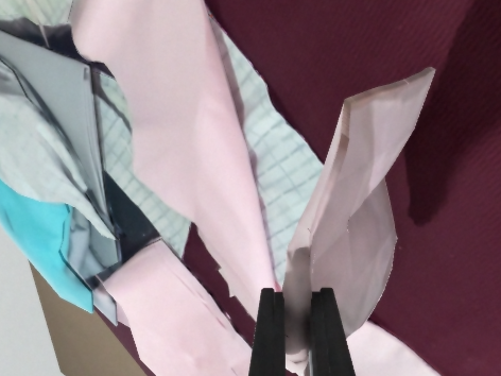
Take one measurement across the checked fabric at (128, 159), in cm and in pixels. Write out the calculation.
True size ~ 15.9 cm
Opposite edges: (95, 96), (178, 256)
Size in the image = sqrt((178 - 95)**2 + (256 - 96)**2) = 180 px
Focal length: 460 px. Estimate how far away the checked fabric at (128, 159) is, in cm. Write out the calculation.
Distance = focal length * true size / size in the image = 460 * 15.9 / 180 = 40.6 cm
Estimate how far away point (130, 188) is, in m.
0.436
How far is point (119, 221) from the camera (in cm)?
48.0
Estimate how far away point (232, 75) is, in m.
0.305
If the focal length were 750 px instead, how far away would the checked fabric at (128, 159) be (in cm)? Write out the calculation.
Distance = focal length * true size / size in the image = 750 * 15.9 / 180 = 66.2 cm
